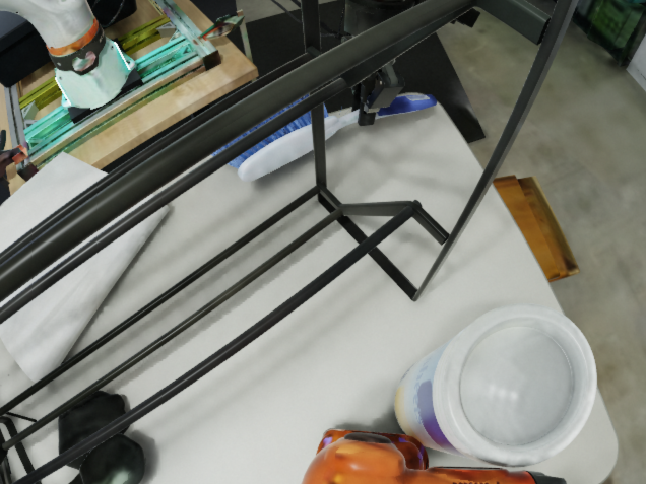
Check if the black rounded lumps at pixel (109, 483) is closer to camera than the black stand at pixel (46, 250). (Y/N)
N

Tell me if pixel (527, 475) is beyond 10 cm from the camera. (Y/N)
Y

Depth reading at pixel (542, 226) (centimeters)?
approximately 87.6 cm

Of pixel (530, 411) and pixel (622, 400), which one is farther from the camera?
pixel (622, 400)

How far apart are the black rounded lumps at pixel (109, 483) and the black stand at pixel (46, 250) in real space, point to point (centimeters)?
approximately 36.6 cm

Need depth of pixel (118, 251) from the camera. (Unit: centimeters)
approximately 46.3 cm

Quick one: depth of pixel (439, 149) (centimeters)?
approximately 55.2 cm

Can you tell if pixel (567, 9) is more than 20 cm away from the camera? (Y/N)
N

